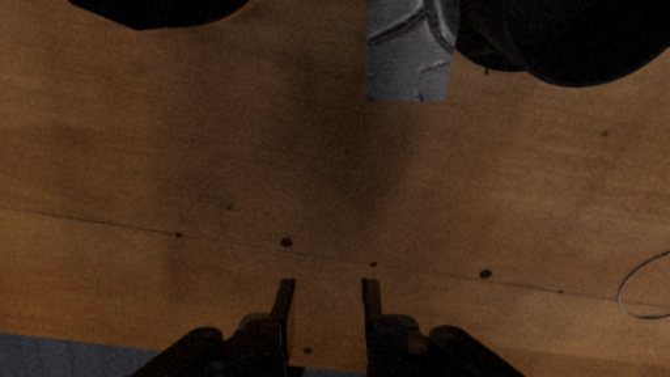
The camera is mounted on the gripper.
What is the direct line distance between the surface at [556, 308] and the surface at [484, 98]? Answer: 21.3 centimeters
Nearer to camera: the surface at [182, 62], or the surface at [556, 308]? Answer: the surface at [182, 62]
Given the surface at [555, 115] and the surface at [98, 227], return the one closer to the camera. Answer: the surface at [555, 115]
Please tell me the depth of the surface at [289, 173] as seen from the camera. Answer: 28.5 centimeters
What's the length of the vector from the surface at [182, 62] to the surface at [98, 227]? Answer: 14.5 centimeters
